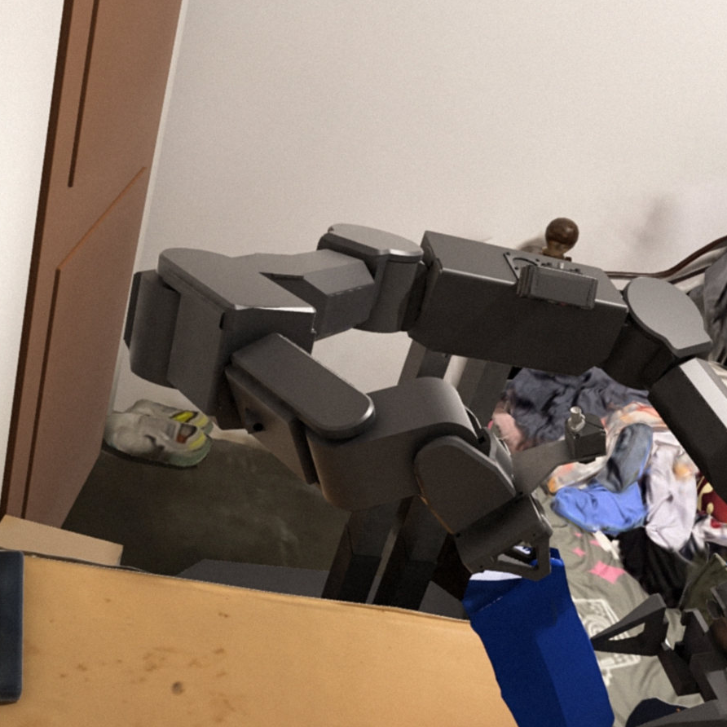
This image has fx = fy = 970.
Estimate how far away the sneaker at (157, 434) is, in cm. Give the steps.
True size ≈ 10.8 cm
Endpoints: (153, 460), (161, 418)
Size in the image = √((161 - 153)² + (460 - 418)²) = 43 px
Distance from the camera = focal length · true size / size in the image = 970 · 10.8 / 43 = 243.6 cm
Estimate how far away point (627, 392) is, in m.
2.09
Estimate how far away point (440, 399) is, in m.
0.68
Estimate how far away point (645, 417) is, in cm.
205.3
